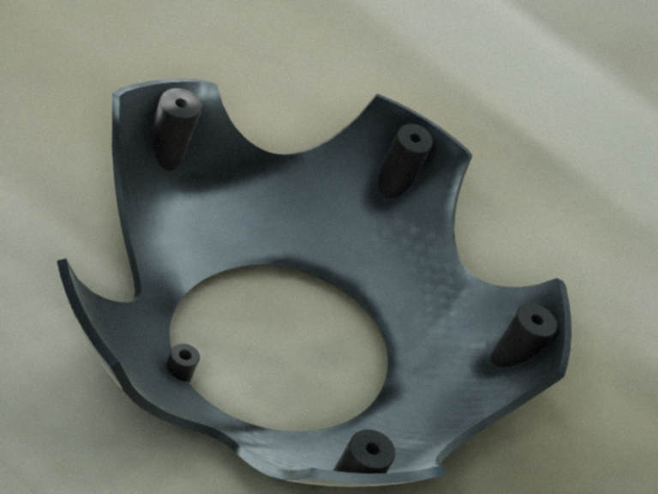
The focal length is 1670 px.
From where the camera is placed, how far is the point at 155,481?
0.356 meters

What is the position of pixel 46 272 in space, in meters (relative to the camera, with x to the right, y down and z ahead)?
(-0.065, 0.006, 0.385)

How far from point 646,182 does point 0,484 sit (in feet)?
0.674

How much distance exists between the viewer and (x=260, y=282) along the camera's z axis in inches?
15.78

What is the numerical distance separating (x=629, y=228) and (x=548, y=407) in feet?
0.233

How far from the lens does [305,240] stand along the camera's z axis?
40.5 centimetres

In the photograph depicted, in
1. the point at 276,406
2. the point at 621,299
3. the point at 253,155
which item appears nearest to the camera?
the point at 276,406

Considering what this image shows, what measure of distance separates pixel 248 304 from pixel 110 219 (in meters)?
0.039

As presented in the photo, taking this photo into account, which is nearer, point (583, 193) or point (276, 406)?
point (276, 406)

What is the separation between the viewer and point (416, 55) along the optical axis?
0.472 meters

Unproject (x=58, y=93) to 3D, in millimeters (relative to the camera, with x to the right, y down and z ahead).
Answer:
(-69, -39, 424)

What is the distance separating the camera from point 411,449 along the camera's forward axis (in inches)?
14.29

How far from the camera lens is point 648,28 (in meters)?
0.509

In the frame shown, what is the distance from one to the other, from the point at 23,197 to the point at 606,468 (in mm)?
152

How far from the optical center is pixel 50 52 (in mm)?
433

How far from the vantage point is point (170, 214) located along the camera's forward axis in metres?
0.391

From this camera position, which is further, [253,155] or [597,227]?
[597,227]
